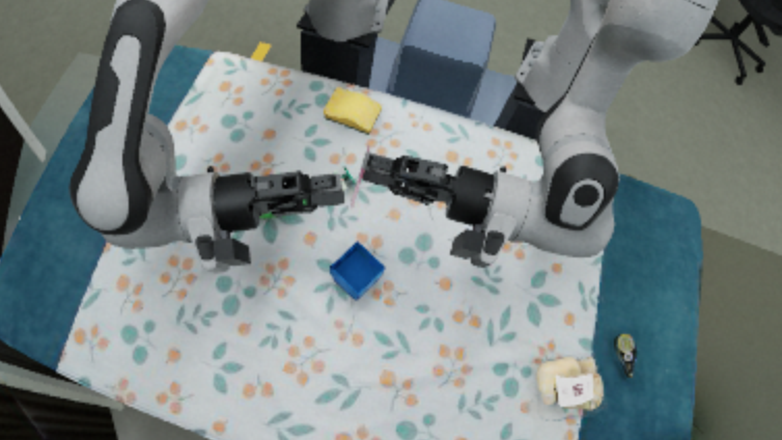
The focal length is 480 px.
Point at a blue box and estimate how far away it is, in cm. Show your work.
Pixel: (353, 272)
Opposite edges: (340, 287), (372, 255)
Size in the image = √((372 − 340)² + (287 − 255)²) = 45 px
True size ≈ 7.1 cm
Depth = focal length × true size ÷ size in the image = 480 × 7.1 ÷ 45 = 75.7 cm
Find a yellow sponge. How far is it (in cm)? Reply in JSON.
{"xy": [359, 119], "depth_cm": 85.3}
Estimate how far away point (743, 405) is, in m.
1.692
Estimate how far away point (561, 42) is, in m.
0.886
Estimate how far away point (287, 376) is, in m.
0.672
